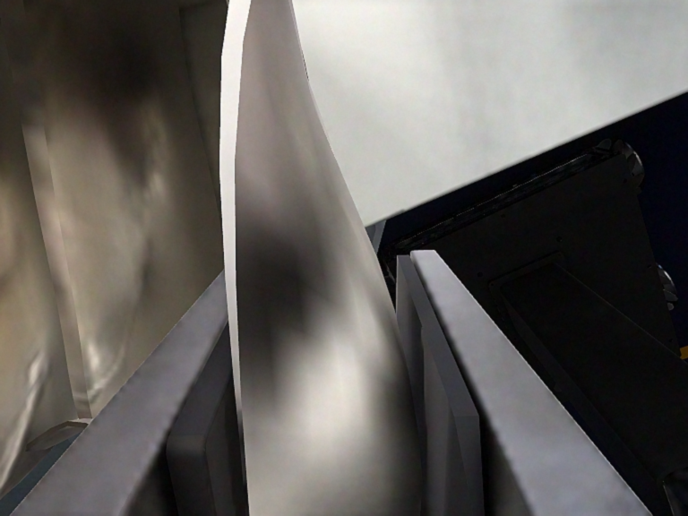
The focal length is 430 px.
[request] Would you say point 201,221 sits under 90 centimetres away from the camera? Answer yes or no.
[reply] Yes.
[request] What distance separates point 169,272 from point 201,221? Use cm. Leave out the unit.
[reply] 6.2
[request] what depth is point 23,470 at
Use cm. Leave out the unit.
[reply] 22.2
